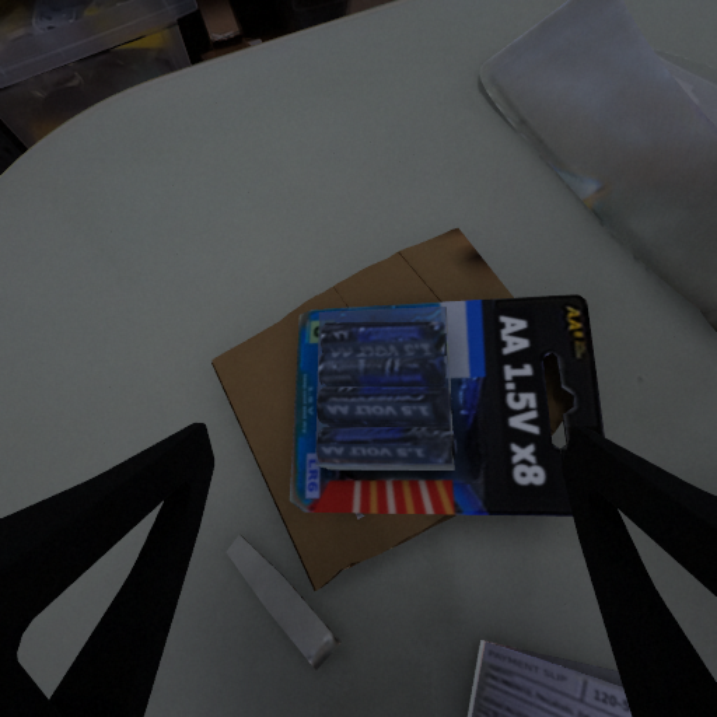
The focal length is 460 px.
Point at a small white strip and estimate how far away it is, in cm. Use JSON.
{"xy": [275, 591], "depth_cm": 21.7}
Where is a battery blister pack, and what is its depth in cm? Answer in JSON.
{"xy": [471, 429], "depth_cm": 18.7}
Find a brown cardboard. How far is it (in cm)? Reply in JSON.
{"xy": [332, 545], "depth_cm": 18.6}
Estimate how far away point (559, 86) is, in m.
0.285
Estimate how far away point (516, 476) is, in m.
0.180
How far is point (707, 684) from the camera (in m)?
0.081
